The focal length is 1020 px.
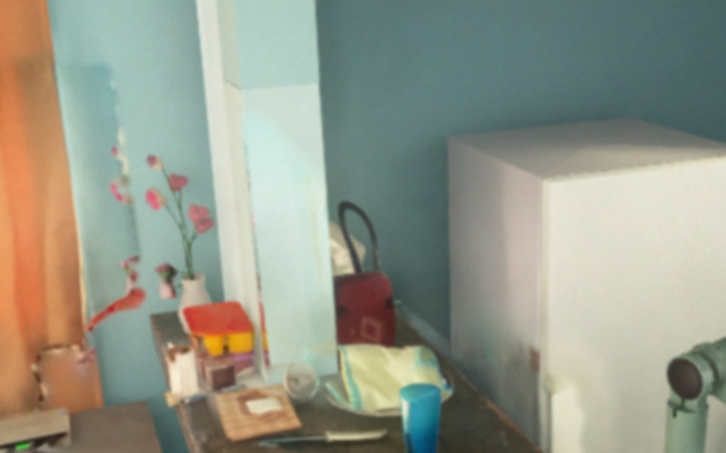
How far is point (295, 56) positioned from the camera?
2076 millimetres

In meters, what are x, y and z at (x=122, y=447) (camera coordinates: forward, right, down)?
(2.404, -0.574, 0.528)

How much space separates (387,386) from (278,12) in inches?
30.59

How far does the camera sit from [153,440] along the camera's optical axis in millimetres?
2435

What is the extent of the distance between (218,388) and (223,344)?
9.6 centimetres

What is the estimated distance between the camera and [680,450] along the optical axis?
1.19 metres

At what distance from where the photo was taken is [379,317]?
2303 mm

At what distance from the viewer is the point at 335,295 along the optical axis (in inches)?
89.05

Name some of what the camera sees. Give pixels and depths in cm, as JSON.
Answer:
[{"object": "pale yellow cloth", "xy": [367, 372], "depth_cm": 207.8}, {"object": "cream rectangular box", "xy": [18, 442], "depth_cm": 238.9}, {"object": "square light-brown board", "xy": [273, 420], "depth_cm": 203.9}]

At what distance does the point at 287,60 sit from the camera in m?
2.07

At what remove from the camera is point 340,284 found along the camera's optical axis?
89.43 inches

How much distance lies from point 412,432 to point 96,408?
1109mm

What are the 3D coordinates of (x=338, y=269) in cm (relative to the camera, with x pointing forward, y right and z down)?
(260.4, -6.3, 11.2)

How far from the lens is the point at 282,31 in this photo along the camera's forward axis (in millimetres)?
2055

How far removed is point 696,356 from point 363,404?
967 mm
